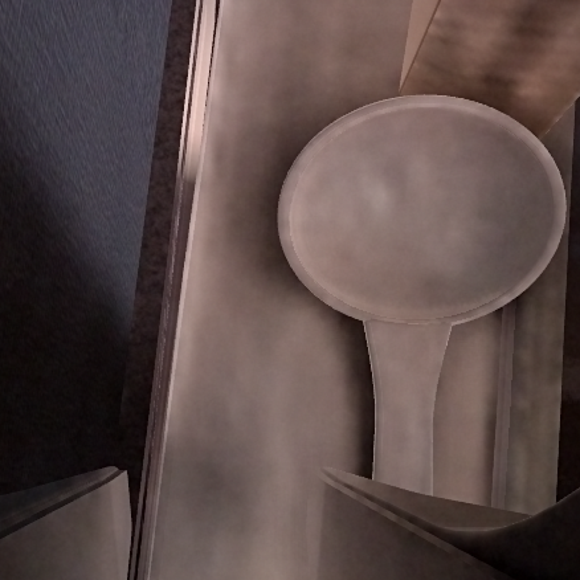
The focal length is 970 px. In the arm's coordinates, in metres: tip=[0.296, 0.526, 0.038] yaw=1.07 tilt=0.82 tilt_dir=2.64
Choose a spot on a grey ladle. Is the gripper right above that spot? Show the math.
Grey ladle: pixel (436, 213)
Spot straight below the gripper: (219, 494)
Error right in the picture: about 0.033 m
Error up in the picture: about 0.041 m
Picture right, in the arm's axes = (cos(yaw), sin(yaw)) = (cos(1.07), sin(1.07)) = (0.480, 0.877)
Picture up, in the arm's axes = (-sin(yaw), cos(yaw)) = (-0.877, 0.480)
Move = error right * picture right + error up * picture up = 0.033 * (0.480, 0.877) + 0.041 * (-0.877, 0.480) = (-0.020, 0.049) m
Target = tip + move = (0.296, 0.526) + (-0.020, 0.049) = (0.276, 0.575) m
Distance to move = sqrt((-0.020)^2 + 0.049^2) = 0.053 m
Lined up (within 0.02 m)? 0.053 >= 0.02, so no
